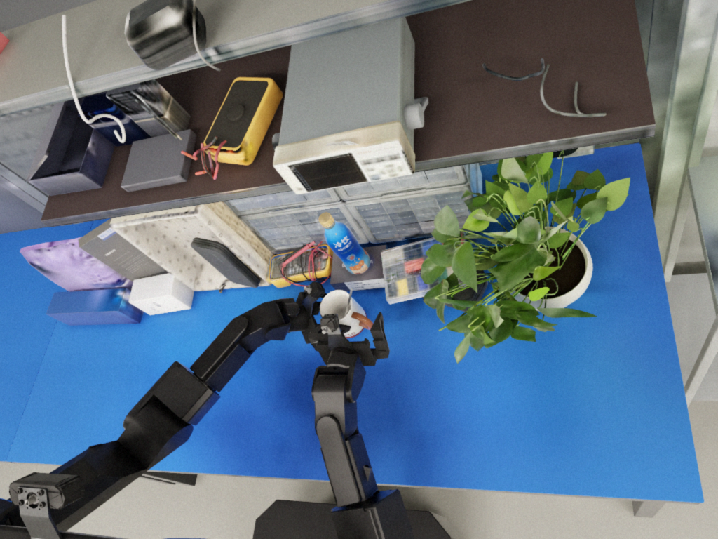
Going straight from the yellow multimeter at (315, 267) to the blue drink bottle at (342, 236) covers 22 cm.
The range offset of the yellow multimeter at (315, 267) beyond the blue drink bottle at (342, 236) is 20 cm.
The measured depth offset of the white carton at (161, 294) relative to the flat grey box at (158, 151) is 36 cm.
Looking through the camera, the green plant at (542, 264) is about 98 cm away.
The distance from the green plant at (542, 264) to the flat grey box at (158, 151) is 76 cm.
